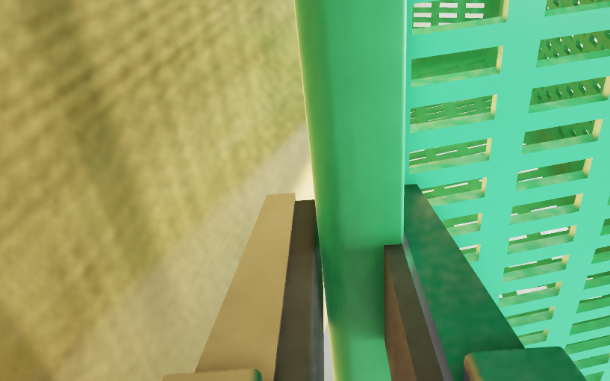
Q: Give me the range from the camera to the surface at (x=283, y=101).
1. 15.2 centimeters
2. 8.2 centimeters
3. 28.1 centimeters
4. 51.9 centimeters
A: 3
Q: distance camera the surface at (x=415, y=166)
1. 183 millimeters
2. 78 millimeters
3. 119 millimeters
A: 2
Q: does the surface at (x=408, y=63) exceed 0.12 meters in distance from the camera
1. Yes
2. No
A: 2
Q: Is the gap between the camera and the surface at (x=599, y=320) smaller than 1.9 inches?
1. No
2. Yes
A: 1
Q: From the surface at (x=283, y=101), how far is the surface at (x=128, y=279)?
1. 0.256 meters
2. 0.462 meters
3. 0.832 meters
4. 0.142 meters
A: 4
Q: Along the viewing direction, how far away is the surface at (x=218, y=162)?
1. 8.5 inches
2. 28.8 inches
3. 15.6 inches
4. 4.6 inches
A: 1
